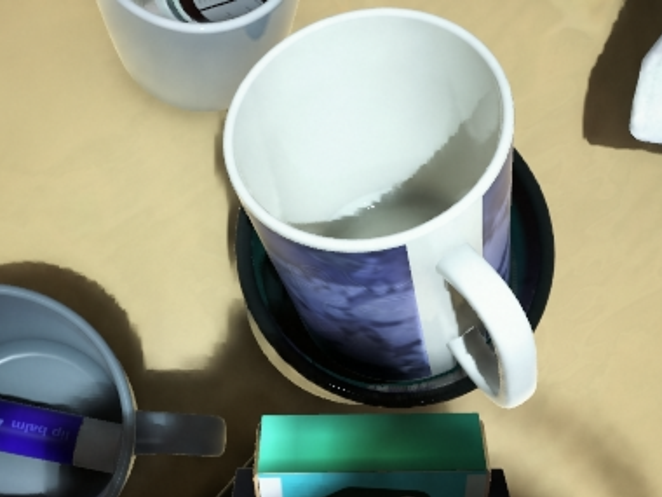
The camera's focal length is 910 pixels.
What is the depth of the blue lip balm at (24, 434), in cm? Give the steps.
True size ~ 1.8 cm
Edge pixels: (21, 454), (31, 406)
Size in pixels = sqrt((31 - 21)**2 + (454 - 406)**2) = 49 px
Distance = focal length * true size / size in pixels = 910 * 1.8 / 49 = 33.4 cm
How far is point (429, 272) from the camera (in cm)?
24.2
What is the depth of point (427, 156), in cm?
30.7
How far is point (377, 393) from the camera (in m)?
0.285
